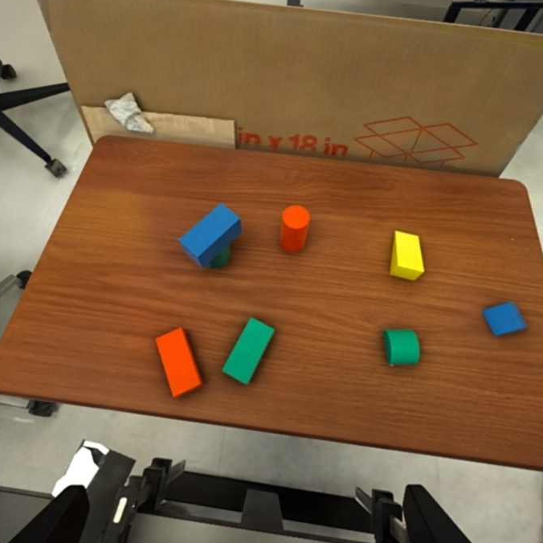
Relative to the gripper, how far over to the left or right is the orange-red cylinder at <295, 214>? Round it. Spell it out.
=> right by three centimetres
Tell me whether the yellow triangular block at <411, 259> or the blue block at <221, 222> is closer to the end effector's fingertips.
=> the blue block
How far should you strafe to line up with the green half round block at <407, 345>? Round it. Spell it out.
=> right by fourteen centimetres
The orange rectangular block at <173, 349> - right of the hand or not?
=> nope
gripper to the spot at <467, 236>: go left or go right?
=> right
